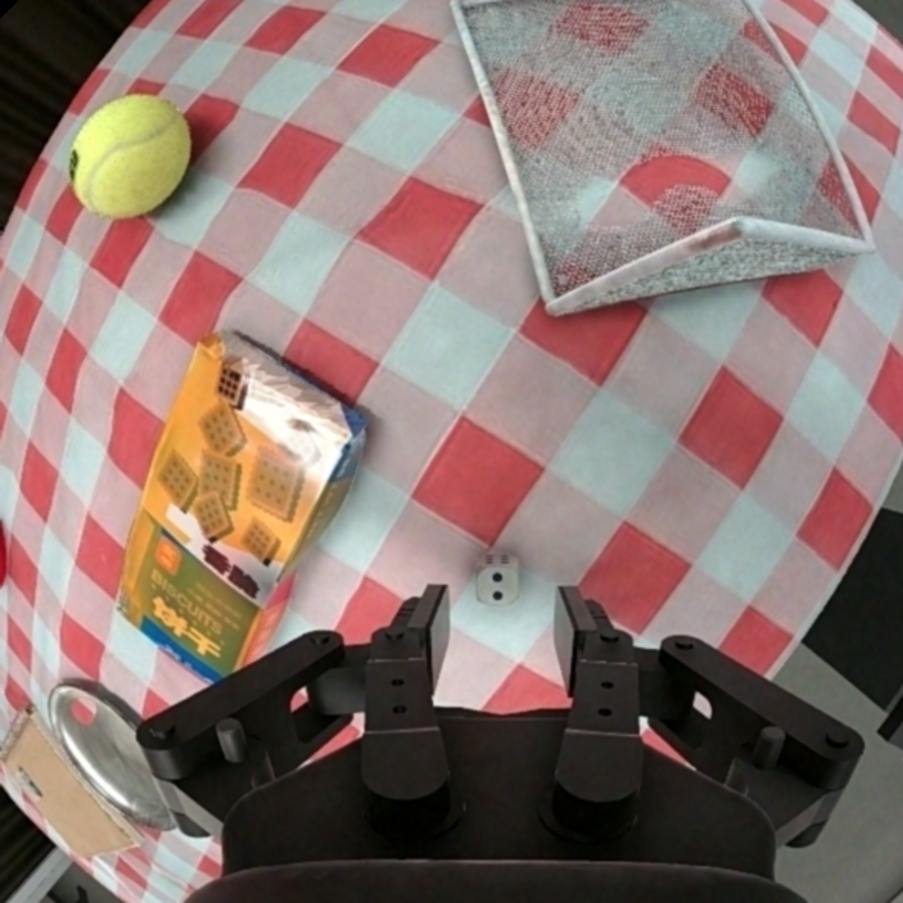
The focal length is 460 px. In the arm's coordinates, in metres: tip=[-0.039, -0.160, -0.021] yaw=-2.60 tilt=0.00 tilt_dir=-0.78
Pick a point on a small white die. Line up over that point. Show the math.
Small white die: at (496, 574)
Spot straight below the gripper: (502, 587)
Gap right in the image: about -0.003 m
Gap up in the image: about 0.005 m
Image right, in the arm's axes = (cos(yaw), sin(yaw)) = (cos(-2.60), sin(-2.60)) = (-0.857, -0.516)
Image up, in the arm's axes = (-sin(yaw), cos(yaw)) = (0.516, -0.857)
Move = gap right * image right + gap up * image up = -0.003 * (-0.857, -0.516) + 0.005 * (0.516, -0.857) = (0.005, -0.003) m
Target = tip + move = (-0.039, -0.160) + (0.005, -0.003) = (-0.034, -0.163) m
Distance to move = sqrt(0.005^2 + (-0.003)^2) = 0.006 m
Lined up to begin with (within 0.02 m)? 0.006 < 0.02, so yes
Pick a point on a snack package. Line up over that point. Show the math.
Snack package: at (267, 446)
Spot straight below the gripper: (502, 587)
Gap right in the image: about -0.093 m
Gap up in the image: about 0.056 m
Image right, in the arm's axes = (cos(yaw), sin(yaw)) = (cos(-2.60), sin(-2.60)) = (-0.857, -0.516)
Image up, in the arm's axes = (-sin(yaw), cos(yaw)) = (0.516, -0.857)
Move = gap right * image right + gap up * image up = -0.093 * (-0.857, -0.516) + 0.056 * (0.516, -0.857) = (0.109, 0.000) m
Target = tip + move = (-0.039, -0.160) + (0.109, 0.000) = (0.070, -0.160) m
Distance to move = sqrt(0.109^2 + 0.000^2) = 0.109 m
Lined up to begin with (within 0.02 m)? 0.109 >= 0.02, so no
